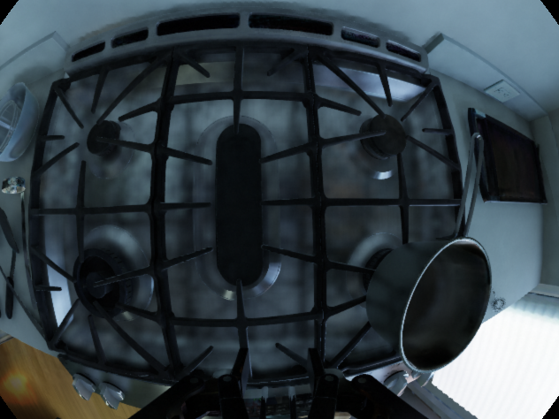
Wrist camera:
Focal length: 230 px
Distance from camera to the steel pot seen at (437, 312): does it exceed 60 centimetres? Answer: no
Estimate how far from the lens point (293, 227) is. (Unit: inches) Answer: 14.1 inches or so.
